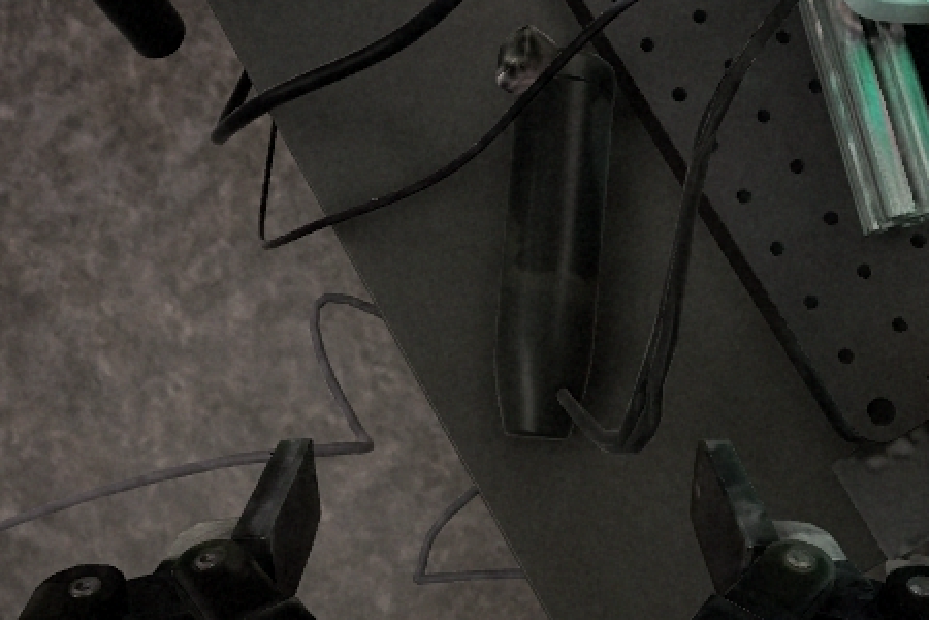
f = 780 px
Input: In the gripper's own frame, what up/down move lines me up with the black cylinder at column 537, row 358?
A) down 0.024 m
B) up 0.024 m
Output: A
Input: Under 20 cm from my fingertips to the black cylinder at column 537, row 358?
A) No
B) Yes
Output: B
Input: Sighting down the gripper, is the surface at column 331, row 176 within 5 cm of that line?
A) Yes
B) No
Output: B
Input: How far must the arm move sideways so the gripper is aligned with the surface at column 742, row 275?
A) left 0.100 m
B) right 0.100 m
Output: B
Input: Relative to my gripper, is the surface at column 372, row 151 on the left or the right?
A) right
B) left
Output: B
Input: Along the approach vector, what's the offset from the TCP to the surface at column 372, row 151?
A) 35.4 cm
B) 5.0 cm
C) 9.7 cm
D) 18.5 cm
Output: D
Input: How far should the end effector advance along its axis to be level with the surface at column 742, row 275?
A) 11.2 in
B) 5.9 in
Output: B
